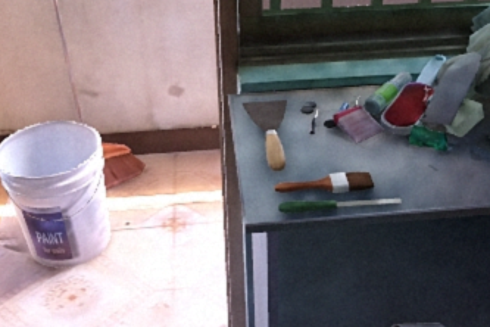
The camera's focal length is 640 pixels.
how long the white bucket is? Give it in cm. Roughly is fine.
Approx. 46 cm.

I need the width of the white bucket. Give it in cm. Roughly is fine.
Approx. 28 cm.

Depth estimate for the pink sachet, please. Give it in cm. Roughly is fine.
Approx. 102 cm.

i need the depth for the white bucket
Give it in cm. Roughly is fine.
Approx. 183 cm.

